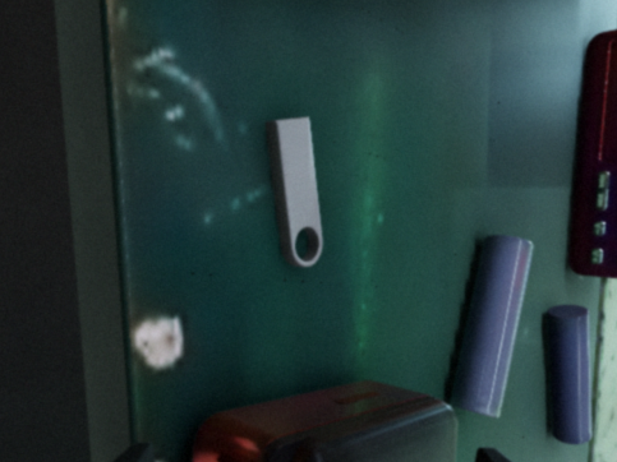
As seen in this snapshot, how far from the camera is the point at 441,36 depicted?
0.683ft

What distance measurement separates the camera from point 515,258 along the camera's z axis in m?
0.221

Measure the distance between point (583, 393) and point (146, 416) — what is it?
225 millimetres

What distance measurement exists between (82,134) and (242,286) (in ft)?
0.167

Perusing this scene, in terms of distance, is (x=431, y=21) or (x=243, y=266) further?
(x=431, y=21)

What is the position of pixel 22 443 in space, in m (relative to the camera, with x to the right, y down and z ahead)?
(-0.412, 0.307, 0.822)

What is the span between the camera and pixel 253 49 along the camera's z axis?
14.8 centimetres

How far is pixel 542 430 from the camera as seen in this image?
28.9cm

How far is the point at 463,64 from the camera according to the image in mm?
219

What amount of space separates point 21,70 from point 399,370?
795mm

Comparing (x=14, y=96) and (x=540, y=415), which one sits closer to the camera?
(x=540, y=415)

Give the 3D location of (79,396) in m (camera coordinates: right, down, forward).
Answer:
(-0.351, 0.255, 0.885)

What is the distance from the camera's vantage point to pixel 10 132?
808 millimetres

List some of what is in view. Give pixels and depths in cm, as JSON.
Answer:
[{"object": "loose battery", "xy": [571, 347], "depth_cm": 27.5}, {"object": "usb stick", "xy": [302, 183], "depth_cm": 15.5}]

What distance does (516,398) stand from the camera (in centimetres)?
26.6

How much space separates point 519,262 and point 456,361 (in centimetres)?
4.3

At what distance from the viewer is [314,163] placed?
6.50 inches

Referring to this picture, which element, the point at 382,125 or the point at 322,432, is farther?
the point at 382,125
